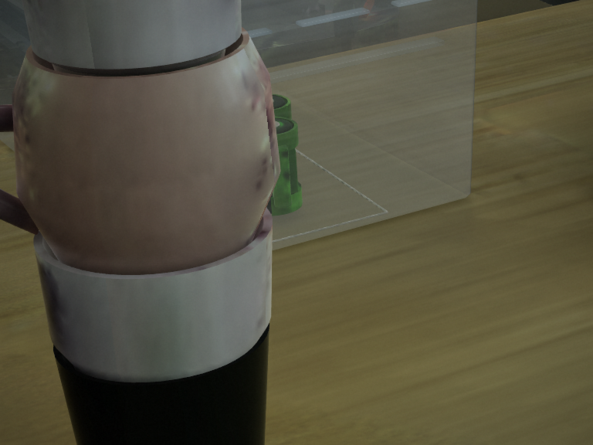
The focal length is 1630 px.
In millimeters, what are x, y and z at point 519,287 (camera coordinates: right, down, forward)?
(118, 34, 859)

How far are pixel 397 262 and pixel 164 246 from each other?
1.329 feet

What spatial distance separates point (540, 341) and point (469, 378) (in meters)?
0.051

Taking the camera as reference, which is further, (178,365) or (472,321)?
(472,321)

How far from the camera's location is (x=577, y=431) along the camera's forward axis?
719mm

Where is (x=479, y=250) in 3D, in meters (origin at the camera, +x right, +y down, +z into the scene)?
(0.102, 0.016, 0.905)

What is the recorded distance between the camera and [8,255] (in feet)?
3.073

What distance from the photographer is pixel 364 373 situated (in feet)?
2.560

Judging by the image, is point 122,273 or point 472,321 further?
point 472,321

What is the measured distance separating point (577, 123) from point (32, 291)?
0.400m

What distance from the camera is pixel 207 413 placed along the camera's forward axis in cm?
53.6

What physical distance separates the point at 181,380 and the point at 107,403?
26mm

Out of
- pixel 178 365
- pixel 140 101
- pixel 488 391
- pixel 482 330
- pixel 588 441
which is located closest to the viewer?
pixel 140 101

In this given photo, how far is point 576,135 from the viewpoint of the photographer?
1065 millimetres

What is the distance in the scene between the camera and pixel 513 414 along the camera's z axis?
736 millimetres

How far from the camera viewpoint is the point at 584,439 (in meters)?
0.712

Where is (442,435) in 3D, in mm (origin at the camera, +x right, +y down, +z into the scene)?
(65, 95, 723)

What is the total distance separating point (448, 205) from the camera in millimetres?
967

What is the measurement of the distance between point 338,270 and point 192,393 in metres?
0.366

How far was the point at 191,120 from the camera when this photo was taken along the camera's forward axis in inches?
19.24

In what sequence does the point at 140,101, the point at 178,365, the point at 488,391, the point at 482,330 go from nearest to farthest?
the point at 140,101 → the point at 178,365 → the point at 488,391 → the point at 482,330

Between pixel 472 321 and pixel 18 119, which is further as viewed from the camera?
pixel 472 321

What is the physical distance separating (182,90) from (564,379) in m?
0.338
